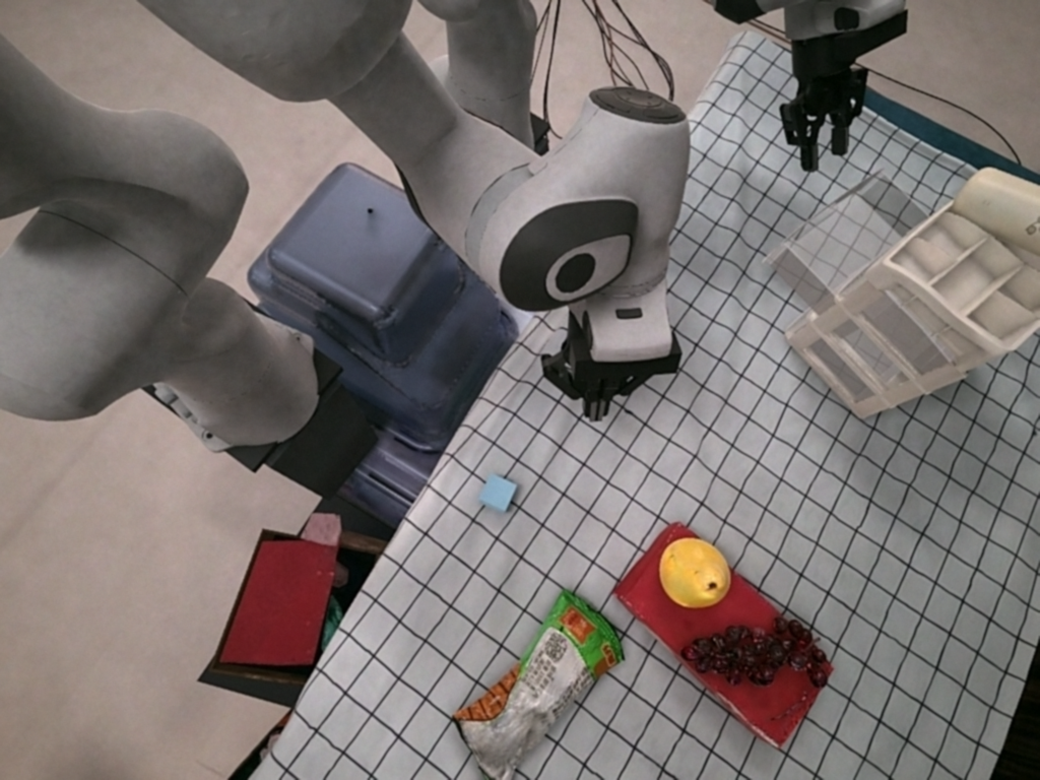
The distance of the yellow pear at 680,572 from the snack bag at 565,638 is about 152 millimeters.
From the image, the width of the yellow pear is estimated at 75 millimeters.
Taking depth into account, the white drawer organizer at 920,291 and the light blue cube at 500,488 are 514 millimeters apart.
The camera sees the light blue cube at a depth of 725 millimeters.
